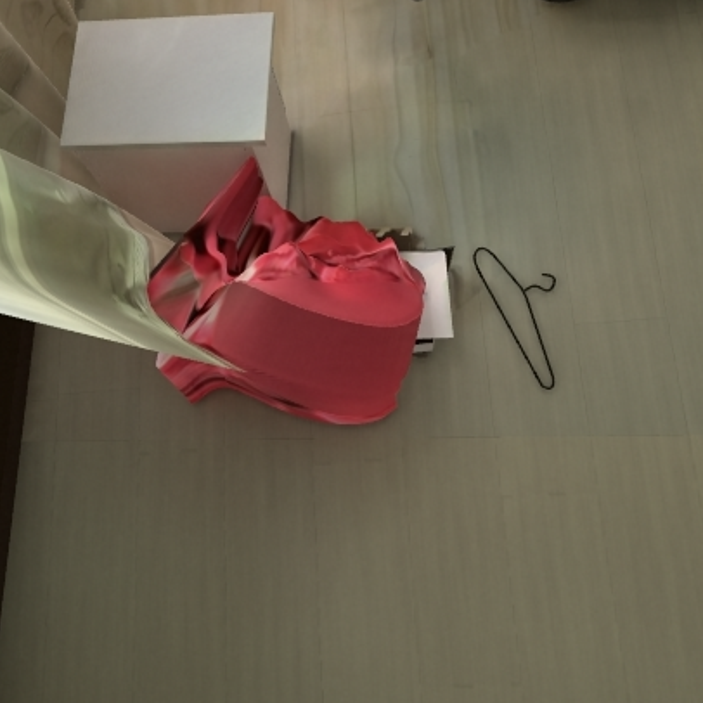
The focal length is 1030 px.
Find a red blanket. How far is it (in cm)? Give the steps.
Location: (257, 264)
Endpoints: (170, 249), (401, 385)
Size in the image = √((401 − 170)² + (385 − 249)²) = 268 px
True size ≈ 54.1 cm
Distance from the camera = focal length × true size / size in the image = 1030 × 54.1 / 268 = 207.9 cm
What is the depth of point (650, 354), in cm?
218.6
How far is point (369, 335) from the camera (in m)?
1.976
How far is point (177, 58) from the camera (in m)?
2.116
